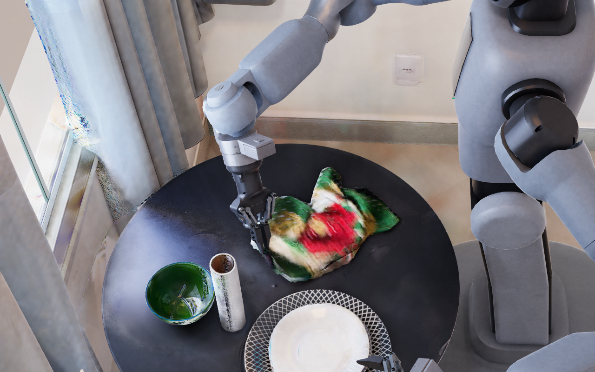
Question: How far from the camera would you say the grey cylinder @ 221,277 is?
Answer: about 1.80 m

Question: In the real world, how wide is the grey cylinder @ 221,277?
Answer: about 0.05 m

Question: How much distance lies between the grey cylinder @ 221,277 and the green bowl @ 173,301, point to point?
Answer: about 0.23 m

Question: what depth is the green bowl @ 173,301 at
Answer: about 2.00 m

